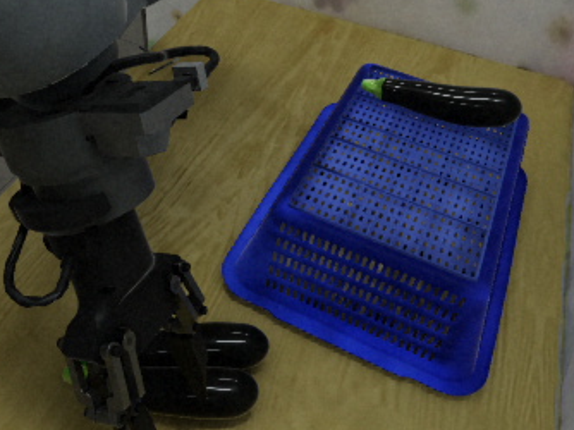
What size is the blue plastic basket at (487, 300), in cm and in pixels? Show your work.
True size ≈ 27.5 cm
Opposite edges: (278, 174), (511, 264)
Apparent size = √((511 − 278)² + (264 − 174)²) = 250 px
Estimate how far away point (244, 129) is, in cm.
73.9
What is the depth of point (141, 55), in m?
0.294
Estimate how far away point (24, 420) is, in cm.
47.2
